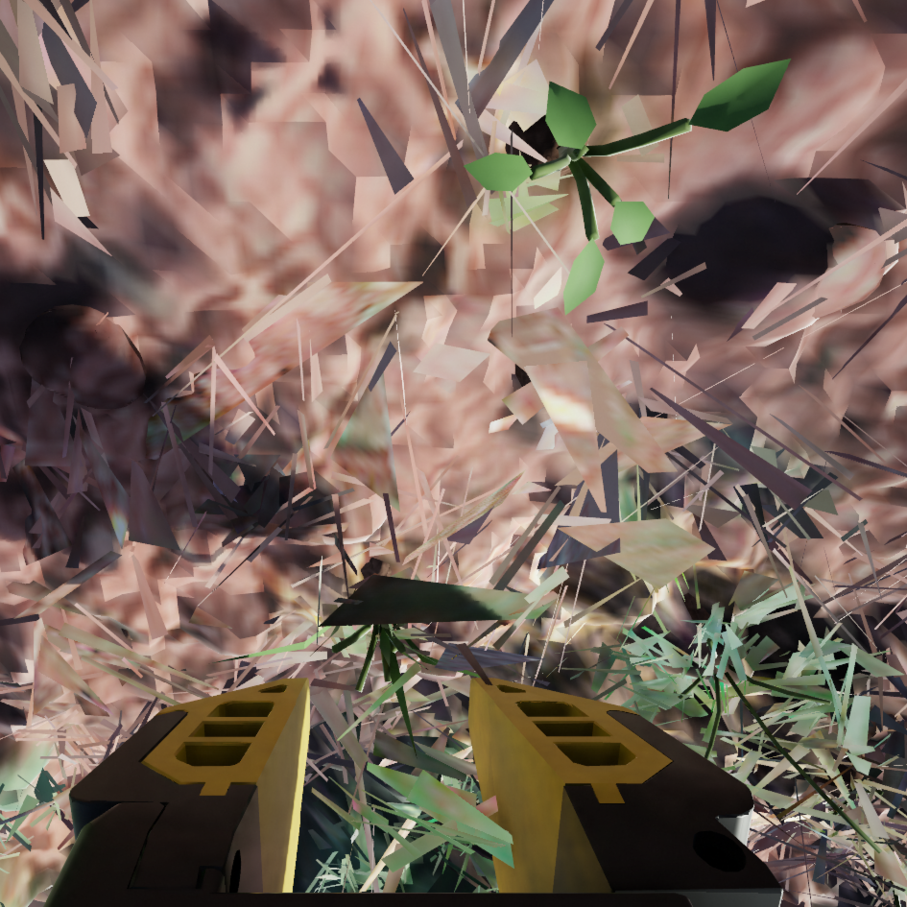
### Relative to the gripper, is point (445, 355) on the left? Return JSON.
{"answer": false}

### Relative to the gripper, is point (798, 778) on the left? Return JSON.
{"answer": false}

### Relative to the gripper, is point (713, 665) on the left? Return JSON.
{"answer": false}

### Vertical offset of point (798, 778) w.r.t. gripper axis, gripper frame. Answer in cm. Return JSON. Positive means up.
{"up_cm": -6}

